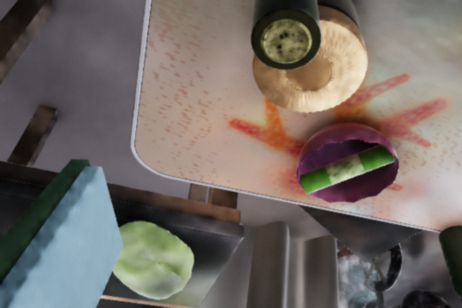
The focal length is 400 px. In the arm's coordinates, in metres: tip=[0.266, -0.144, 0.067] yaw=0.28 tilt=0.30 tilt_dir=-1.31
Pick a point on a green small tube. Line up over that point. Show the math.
Green small tube: pixel (346, 169)
Where the gripper would land: (298, 25)
Offset right in the image ≈ 0.041 m
Offset up in the image ≈ -0.141 m
Image right, in the arm's axes = (cos(yaw), sin(yaw)) = (cos(0.28), sin(0.28)) = (0.961, 0.276)
Image up, in the arm's axes = (-sin(yaw), cos(yaw)) = (-0.276, 0.961)
Move = offset right · image right + offset up · image up = 0.041 · (0.961, 0.276) + (-0.141) · (-0.276, 0.961) = (0.078, -0.124) m
Target = tip + move = (0.266, -0.144) + (0.078, -0.124) = (0.344, -0.268) m
Distance to move = √(0.078² + (-0.124)²) = 0.146 m
Lined up already (within 0.02 m)? 0.146 ≥ 0.02, so no
